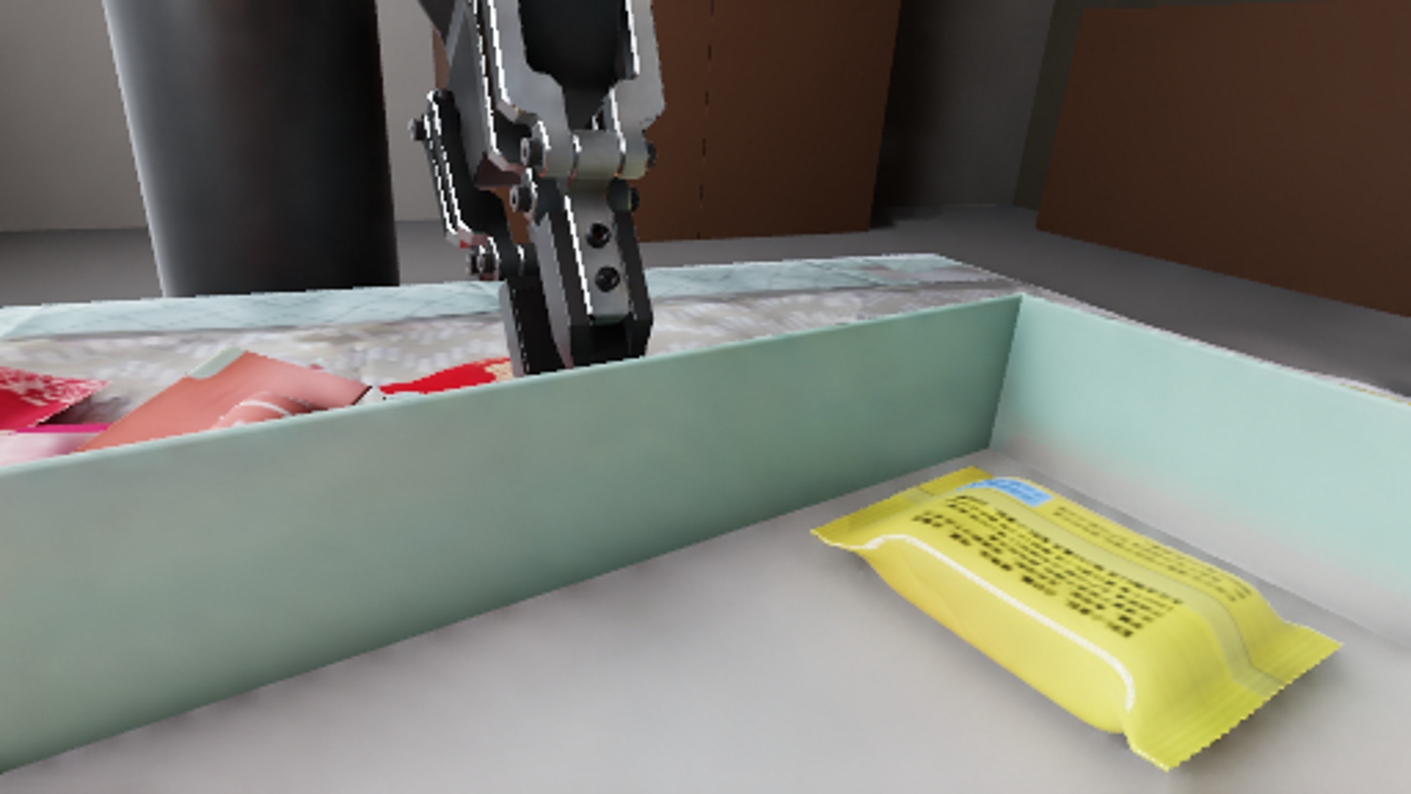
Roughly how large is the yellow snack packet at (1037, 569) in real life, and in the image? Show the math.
Real size: about 8.1 cm
Edges: (912, 488), (1253, 709)
Size in pixels = sqrt((1253 - 912)^2 + (709 - 488)^2) = 406 px
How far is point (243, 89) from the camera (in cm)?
38.7
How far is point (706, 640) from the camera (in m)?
0.157
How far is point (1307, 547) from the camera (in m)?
0.179
